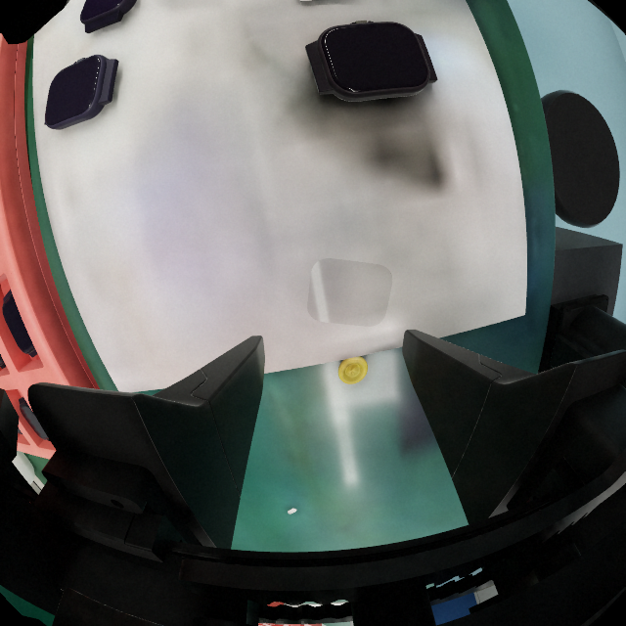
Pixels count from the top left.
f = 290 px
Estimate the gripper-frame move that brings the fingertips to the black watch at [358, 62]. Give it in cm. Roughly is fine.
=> Looks like 1 cm right, 12 cm up and 4 cm forward.
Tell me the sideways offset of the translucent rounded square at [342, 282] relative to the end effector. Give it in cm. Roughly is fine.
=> That's 1 cm right.
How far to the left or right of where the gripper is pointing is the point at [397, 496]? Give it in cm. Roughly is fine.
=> Roughly 8 cm right for the point at [397, 496].
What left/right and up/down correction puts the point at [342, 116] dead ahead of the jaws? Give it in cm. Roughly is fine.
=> Move the gripper 1 cm right and 10 cm up.
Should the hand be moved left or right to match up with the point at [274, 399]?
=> Looks like left.
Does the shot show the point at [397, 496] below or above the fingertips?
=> The point at [397, 496] appears below the fingertips in the shot.
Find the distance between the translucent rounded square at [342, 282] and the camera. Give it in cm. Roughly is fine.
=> I'd estimate 15 cm.
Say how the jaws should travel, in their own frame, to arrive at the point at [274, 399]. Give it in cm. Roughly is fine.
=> The fingertips will meet the point at [274, 399] after a gripper-frame move of 3 cm left, 7 cm down and 6 cm forward.
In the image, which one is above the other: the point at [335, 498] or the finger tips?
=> In the image, the finger tips are above the point at [335, 498].
